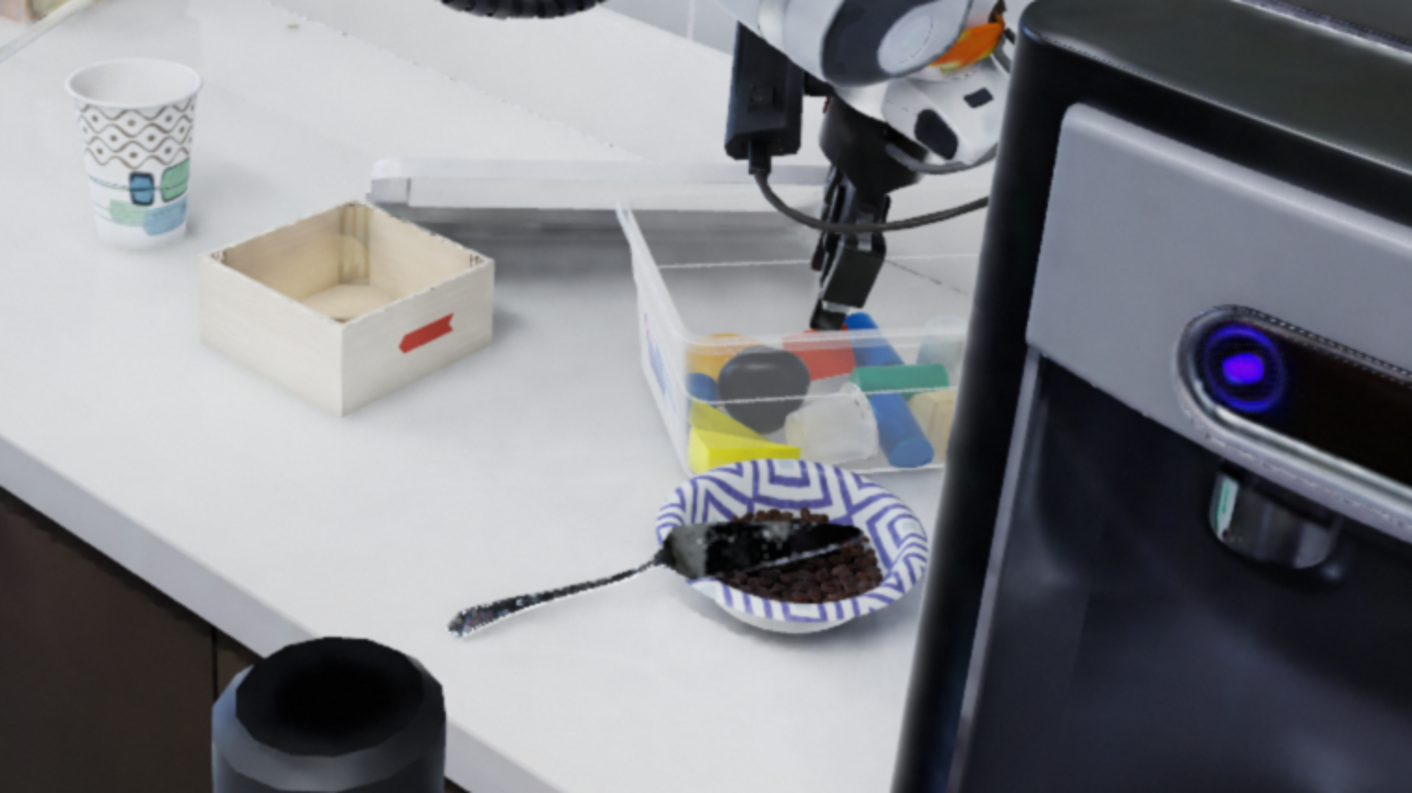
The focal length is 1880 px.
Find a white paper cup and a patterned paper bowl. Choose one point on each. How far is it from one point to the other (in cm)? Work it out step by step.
White paper cup: at (123, 166), depth ≈ 128.6 cm
Patterned paper bowl: at (840, 491), depth ≈ 110.0 cm
Offset in the image plane ≈ 53.0 cm
Depth offset = 128.6 - 110.0 = 18.6 cm
Total distance = sqrt(offset in the image plane^2 + depth offset^2) = sqrt(53.0^2 + 18.6^2) = 56.2 cm
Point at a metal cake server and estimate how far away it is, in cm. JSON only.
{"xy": [755, 552], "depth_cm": 101.6}
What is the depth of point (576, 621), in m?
1.01
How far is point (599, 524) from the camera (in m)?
1.09
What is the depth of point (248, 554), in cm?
102.8
